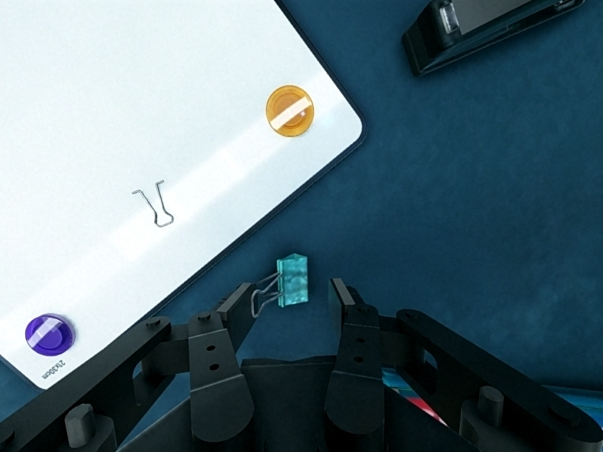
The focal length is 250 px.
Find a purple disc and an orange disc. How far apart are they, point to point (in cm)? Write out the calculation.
Purple disc: pixel (57, 341), depth ~ 17.3 cm
Orange disc: pixel (285, 102), depth ~ 15.6 cm
Gap across the image ~ 21.9 cm
Depth gap = 17.3 - 15.6 = 1.7 cm
Distance = sqrt(gap across the image**2 + depth gap**2) = sqrt(21.9**2 + 1.7**2) = 22.0 cm
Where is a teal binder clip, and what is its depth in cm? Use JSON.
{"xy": [297, 286], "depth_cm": 17.3}
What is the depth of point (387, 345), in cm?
10.1
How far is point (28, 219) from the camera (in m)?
0.17
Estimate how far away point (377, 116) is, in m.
0.17
